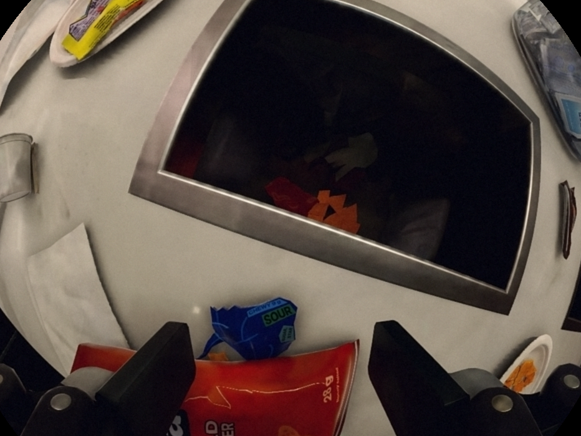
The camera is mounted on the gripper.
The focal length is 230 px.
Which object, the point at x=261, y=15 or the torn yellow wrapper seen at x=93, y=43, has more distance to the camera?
the point at x=261, y=15
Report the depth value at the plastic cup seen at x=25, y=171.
9.4 cm
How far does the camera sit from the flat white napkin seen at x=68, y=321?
10.6 cm
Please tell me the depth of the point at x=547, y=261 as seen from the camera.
12.4 cm
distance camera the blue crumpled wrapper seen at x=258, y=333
10.3 cm
